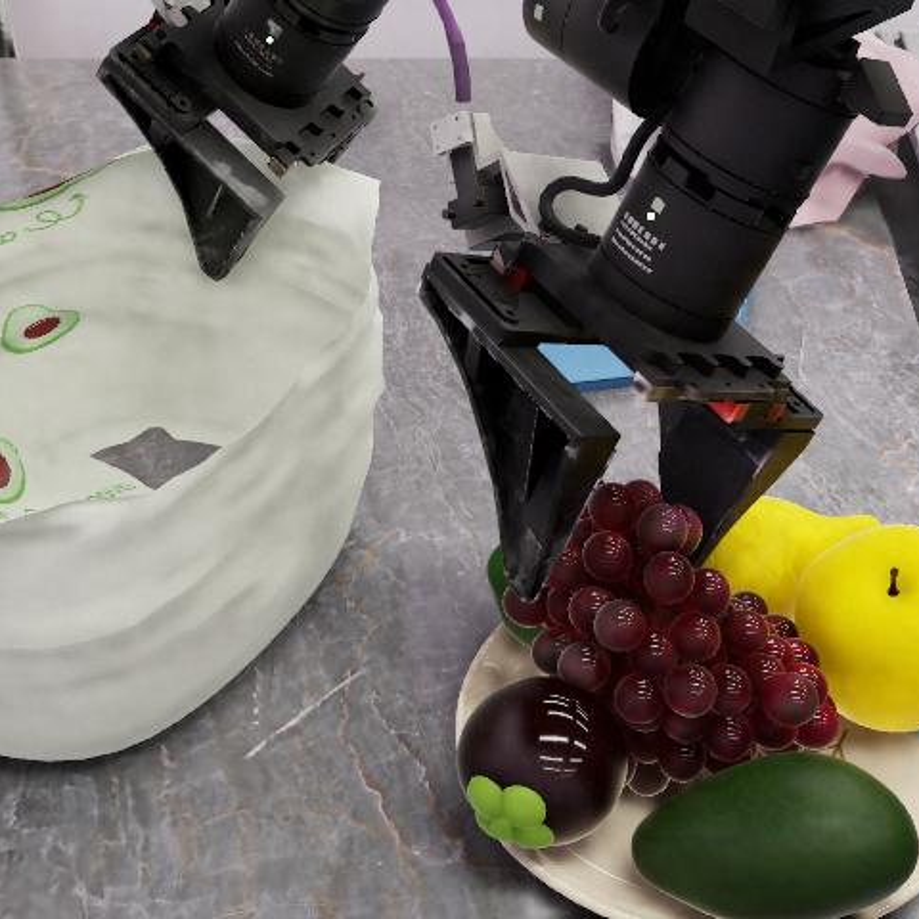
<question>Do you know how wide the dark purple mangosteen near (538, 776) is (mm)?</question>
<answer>approximately 63 mm</answer>
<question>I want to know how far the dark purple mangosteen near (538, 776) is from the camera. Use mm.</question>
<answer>approximately 533 mm</answer>
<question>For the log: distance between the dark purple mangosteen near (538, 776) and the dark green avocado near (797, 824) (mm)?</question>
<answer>approximately 90 mm</answer>
